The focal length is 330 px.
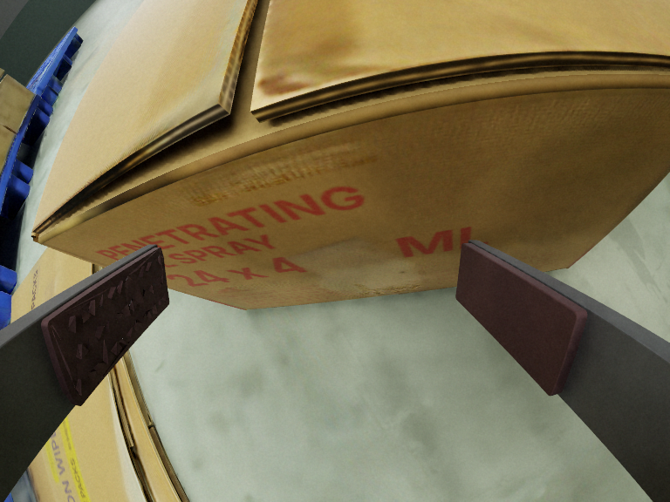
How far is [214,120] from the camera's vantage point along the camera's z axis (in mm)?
73

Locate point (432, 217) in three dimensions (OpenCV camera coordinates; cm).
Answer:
(3.7, -1.3, 12.1)

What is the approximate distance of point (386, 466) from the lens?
0.223m

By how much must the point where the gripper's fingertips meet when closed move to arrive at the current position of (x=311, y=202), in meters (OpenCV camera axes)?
(-0.001, -0.023, 0.009)

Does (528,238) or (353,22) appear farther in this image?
(528,238)

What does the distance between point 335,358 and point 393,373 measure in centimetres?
5.1

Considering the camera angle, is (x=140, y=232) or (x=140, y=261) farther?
(x=140, y=232)

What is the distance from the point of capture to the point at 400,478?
8.49 inches

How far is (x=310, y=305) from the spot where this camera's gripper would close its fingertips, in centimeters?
19.6

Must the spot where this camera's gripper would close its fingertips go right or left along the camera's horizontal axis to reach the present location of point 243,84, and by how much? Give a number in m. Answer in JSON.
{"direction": "left", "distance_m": 0.021}

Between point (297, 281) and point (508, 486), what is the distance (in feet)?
0.754

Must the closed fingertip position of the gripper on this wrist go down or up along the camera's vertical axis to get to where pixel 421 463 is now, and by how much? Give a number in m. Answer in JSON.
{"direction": "down", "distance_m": 0.160}

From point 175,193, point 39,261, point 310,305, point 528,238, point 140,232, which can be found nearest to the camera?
point 175,193

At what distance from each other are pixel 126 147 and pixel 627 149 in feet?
0.522

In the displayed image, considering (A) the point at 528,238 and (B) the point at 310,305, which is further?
(B) the point at 310,305

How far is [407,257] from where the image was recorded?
16.7 centimetres

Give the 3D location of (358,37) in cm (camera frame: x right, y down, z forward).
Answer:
(0.6, -5.1, 6.7)

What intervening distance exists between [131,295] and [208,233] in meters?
0.057

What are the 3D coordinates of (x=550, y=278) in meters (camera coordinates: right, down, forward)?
(0.049, 0.006, 0.063)

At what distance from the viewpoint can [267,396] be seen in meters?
0.276

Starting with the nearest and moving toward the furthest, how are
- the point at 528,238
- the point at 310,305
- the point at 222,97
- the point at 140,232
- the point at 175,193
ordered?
the point at 222,97, the point at 175,193, the point at 140,232, the point at 528,238, the point at 310,305

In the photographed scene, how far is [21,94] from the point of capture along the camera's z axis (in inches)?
31.11

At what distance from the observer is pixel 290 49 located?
74 millimetres

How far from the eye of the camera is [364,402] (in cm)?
24.7

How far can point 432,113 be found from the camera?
0.068m

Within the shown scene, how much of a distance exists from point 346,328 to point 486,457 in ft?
0.526
